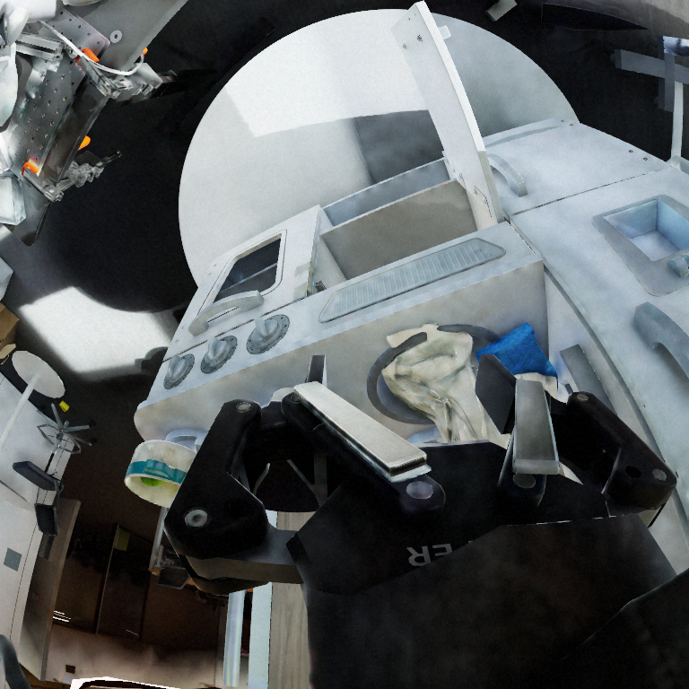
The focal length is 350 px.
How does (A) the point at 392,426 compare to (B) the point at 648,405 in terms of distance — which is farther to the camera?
(A) the point at 392,426

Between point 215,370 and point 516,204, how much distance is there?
388 millimetres

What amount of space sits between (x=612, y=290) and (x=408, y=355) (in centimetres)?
19.6

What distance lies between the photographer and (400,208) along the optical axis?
49.7cm

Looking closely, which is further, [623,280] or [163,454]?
[163,454]

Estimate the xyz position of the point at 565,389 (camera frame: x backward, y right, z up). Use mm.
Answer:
(-248, 183, -37)

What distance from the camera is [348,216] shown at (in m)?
0.619

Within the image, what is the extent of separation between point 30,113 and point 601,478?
29.92 inches

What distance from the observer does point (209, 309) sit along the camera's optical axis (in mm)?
437

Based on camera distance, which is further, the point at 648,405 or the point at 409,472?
the point at 648,405

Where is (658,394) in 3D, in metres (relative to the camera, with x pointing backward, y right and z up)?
(-0.147, 0.187, -0.030)

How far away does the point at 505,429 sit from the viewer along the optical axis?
0.428ft

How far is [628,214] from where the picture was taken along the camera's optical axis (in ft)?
0.827

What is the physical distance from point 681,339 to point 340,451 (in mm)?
200

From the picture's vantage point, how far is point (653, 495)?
6.4 centimetres

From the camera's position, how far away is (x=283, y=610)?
1263 mm

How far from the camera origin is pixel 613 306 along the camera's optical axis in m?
0.200
